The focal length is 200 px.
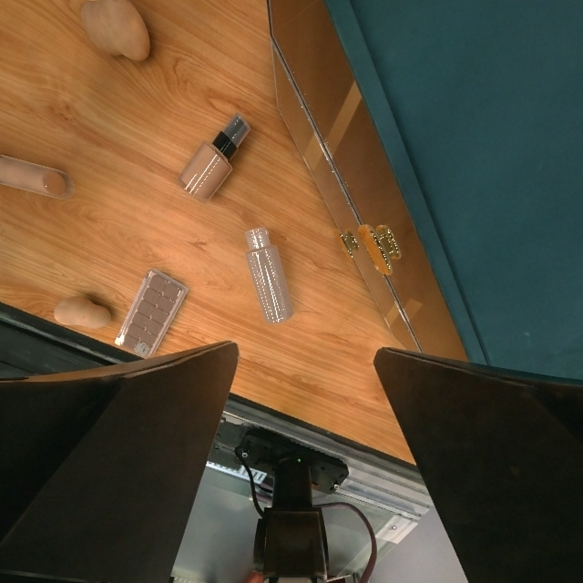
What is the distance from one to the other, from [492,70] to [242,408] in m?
0.438

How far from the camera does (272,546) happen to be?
0.225 meters

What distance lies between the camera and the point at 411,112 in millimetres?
90

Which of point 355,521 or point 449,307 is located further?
point 355,521

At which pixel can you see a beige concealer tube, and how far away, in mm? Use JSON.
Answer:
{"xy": [15, 174], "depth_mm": 212}

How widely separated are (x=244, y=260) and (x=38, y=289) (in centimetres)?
29.5

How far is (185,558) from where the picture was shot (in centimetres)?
44.2

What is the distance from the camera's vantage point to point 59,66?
212mm

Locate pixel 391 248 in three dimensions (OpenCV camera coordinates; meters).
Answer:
(0.068, -0.029, 0.135)

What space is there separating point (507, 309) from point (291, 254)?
0.205 meters

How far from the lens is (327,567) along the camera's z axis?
227mm

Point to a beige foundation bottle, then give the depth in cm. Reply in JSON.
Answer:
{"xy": [201, 173], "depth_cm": 20.8}

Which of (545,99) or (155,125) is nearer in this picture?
(545,99)

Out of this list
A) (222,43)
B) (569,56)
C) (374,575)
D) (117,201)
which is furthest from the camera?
(374,575)

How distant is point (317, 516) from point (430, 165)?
1.260 feet

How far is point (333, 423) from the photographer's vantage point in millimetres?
345

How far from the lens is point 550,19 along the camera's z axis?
0.082 metres

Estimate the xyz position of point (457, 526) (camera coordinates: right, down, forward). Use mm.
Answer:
(45, 64, 54)

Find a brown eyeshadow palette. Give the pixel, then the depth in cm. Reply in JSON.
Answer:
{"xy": [149, 315], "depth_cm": 27.7}

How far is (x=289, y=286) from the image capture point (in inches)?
10.96

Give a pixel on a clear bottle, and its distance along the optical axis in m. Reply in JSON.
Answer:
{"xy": [264, 260], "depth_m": 0.229}
